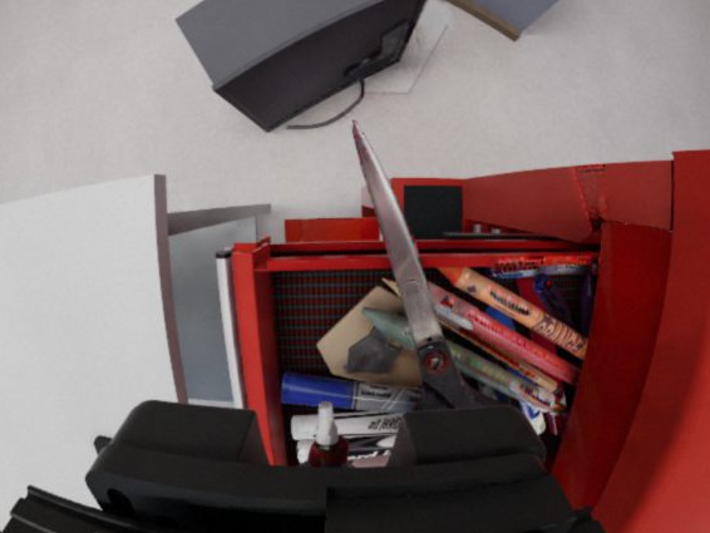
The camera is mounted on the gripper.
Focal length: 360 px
**depth from camera for the light green marker seen at [491, 375]
In centimetres, please.**
The distance between the lens and the light green marker seen at [491, 375] is 17.9 cm.

**i need the depth for the pinkish red marker seen at [501, 334]
In centimetres, please.**
In this image, the depth of the pinkish red marker seen at [501, 334] is roughly 17.4 cm.

**Report the depth value at the dark blue pen seen at [550, 296]. In centimetres, please.**
In this image, the depth of the dark blue pen seen at [550, 296] is roughly 17.1 cm.

**Is the distance from the camera to the spot at pixel [213, 274] smaller than the distance from the camera to the marker pen seen at [309, 386]? (yes/no)**
no

